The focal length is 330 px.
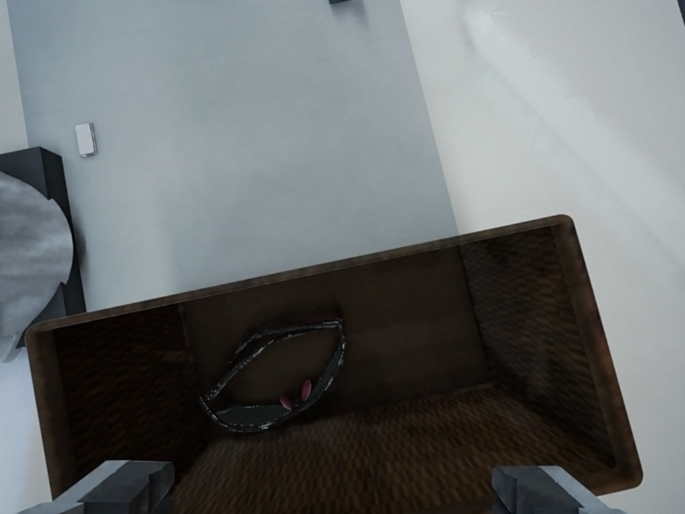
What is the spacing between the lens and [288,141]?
1.035ft

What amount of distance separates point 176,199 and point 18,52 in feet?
0.710

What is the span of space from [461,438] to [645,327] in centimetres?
23.6

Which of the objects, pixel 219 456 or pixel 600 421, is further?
pixel 219 456

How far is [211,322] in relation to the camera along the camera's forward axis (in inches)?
11.65

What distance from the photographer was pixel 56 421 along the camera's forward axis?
0.494ft

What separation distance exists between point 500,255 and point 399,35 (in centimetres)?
24.8

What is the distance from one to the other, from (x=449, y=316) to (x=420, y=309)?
0.028m

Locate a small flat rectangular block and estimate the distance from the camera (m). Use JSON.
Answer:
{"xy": [88, 132], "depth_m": 0.310}

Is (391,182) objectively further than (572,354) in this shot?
Yes

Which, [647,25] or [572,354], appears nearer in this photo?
[572,354]

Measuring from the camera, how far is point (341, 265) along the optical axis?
153mm

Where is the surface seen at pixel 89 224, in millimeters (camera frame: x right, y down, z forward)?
(-238, -31, 306)

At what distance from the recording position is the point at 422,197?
12.32 inches

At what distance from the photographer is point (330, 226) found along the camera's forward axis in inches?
12.17

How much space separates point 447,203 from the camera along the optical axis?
1.026 feet

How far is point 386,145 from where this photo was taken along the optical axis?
12.46 inches

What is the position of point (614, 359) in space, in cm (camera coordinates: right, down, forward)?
(25.6, 9.7, 30.6)
